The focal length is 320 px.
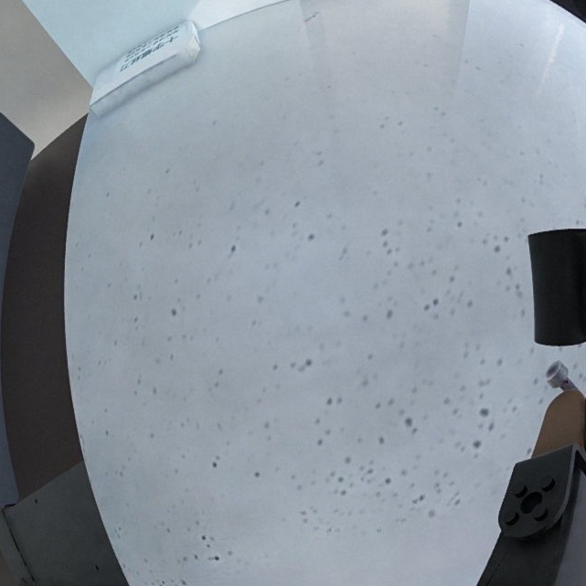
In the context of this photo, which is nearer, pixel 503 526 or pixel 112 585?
pixel 503 526

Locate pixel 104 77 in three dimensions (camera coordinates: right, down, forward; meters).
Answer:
(-0.236, -0.267, 0.279)

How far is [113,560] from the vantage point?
0.275 metres

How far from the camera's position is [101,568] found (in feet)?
0.894

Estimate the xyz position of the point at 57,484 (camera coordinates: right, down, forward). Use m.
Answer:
(-0.366, 0.292, 0.327)

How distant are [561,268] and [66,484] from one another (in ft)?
1.843

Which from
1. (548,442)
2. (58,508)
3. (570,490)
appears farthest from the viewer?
(58,508)

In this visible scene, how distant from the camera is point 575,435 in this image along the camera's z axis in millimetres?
55

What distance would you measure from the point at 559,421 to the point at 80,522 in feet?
1.789

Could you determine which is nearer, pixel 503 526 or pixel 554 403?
pixel 503 526

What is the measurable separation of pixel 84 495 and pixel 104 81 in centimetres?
54.2

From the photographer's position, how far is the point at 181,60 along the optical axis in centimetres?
25.8

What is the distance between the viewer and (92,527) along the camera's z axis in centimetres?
29.6

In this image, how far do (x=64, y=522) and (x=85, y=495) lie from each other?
93mm

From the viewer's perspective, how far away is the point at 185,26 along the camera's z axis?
0.907 feet

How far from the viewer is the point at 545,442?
0.064 metres

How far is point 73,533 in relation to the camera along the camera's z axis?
11.70 inches
